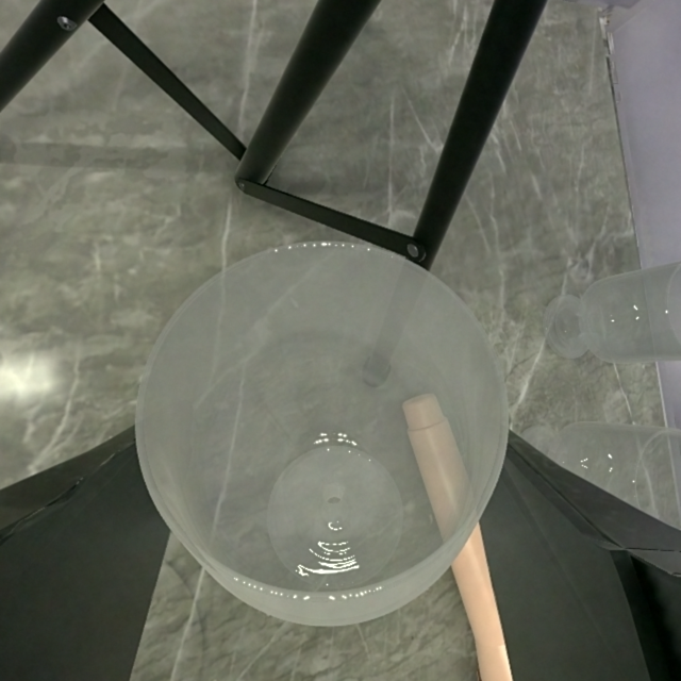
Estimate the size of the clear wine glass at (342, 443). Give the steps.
Real size ≈ 6.3 cm
Edges: (192, 293), (456, 557)
Apparent size = √((456 - 192)² + (557 - 293)²) = 373 px
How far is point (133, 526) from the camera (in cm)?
10.9
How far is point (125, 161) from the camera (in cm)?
32.1
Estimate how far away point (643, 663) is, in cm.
6.2
